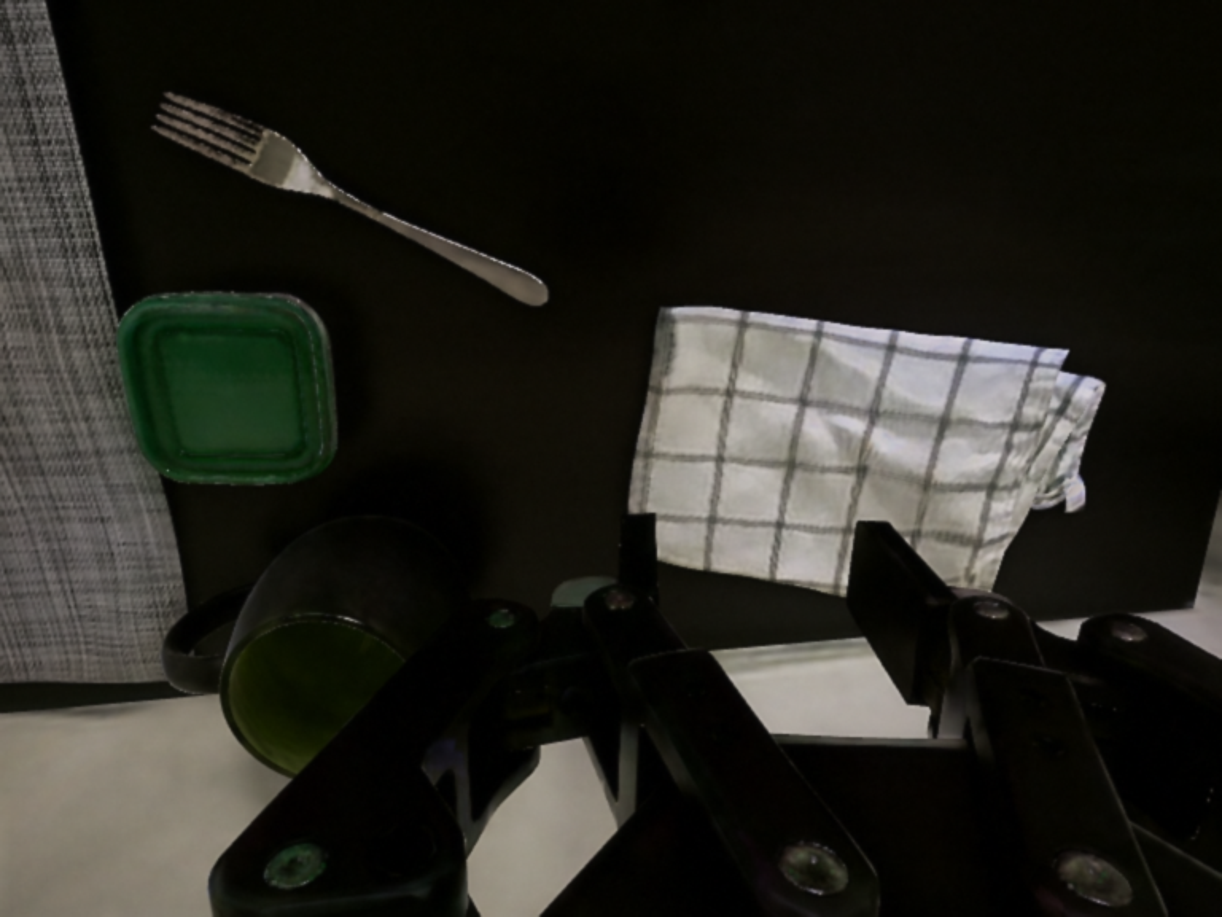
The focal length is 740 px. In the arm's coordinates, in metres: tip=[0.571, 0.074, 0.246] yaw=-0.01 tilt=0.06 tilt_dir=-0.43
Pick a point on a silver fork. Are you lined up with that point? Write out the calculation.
Silver fork: pixel (274, 155)
Where the gripper would land: (651, 349)
Gap right in the picture ≈ -0.175 m
Gap up in the picture ≈ 0.086 m
Picture right, in the arm's axes = (cos(yaw), sin(yaw)) = (cos(-0.01), sin(-0.01)) = (1.000, -0.010)
Picture up, in the arm's axes = (-sin(yaw), cos(yaw)) = (0.010, 1.000)
Move = gap right × picture right + gap up × picture up = -0.175 × (1.000, -0.010) + 0.086 × (0.010, 1.000) = (-0.174, 0.088) m
Target = tip + move = (0.571, 0.074) + (-0.174, 0.088) = (0.397, 0.162) m
Distance to move = √((-0.174)² + 0.088²) = 0.195 m
Lined up (within 0.02 m)? 0.195 ≥ 0.02, so no
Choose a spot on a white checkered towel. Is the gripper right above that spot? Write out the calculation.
White checkered towel: pixel (739, 475)
Where the gripper would land: (651, 349)
Gap right in the picture ≈ 0.049 m
Gap up in the picture ≈ -0.067 m
Picture right, in the arm's axes = (cos(yaw), sin(yaw)) = (cos(-0.01), sin(-0.01)) = (1.000, -0.010)
Picture up, in the arm's axes = (-sin(yaw), cos(yaw)) = (0.010, 1.000)
Move = gap right × picture right + gap up × picture up = 0.049 × (1.000, -0.010) + (-0.067) × (0.010, 1.000) = (0.048, -0.067) m
Target = tip + move = (0.571, 0.074) + (0.048, -0.067) = (0.619, 0.007) m
Distance to move = √(0.048² + (-0.067)²) = 0.082 m
Lined up (within 0.02 m)? 0.082 ≥ 0.02, so no
